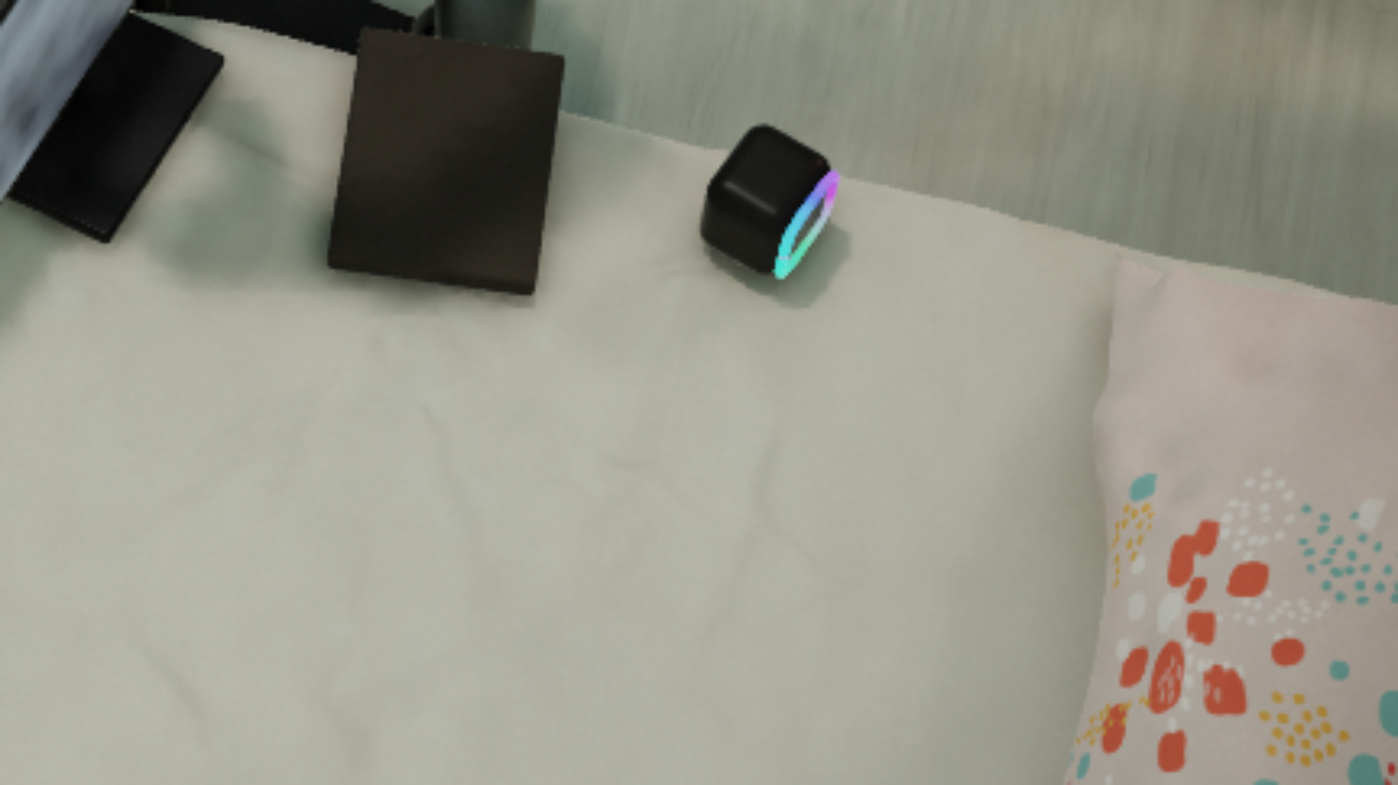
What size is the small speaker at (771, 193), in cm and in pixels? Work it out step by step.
Physical size ≈ 9.6 cm
Edge pixels: (735, 259), (801, 142)
Size in the image = √((801 − 735)² + (259 − 142)²) = 134 px
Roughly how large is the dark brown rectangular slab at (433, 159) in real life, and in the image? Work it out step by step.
Physical size ≈ 15.0 cm
Edge pixels: (344, 147), (551, 176)
Size in the image = √((551 − 344)² + (176 − 147)²) = 209 px
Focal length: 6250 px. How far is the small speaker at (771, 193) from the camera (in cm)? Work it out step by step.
Distance from the camera = focal length × physical size / size in the image = 6250 × 9.6 / 134 = 447.8 cm
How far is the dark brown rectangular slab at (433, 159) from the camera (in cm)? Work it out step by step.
Distance from the camera = focal length × physical size / size in the image = 6250 × 15.0 / 209 = 448.6 cm
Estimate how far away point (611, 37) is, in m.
5.114
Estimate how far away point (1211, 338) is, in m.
4.334
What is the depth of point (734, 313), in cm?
444.9
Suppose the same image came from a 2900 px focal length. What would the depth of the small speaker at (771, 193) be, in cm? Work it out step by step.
Distance from the camera = focal length × physical size / size in the image = 2900 × 9.6 / 134 = 207.8 cm
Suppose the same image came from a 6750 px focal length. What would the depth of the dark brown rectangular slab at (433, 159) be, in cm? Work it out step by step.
Distance from the camera = focal length × physical size / size in the image = 6750 × 15.0 / 209 = 484.4 cm
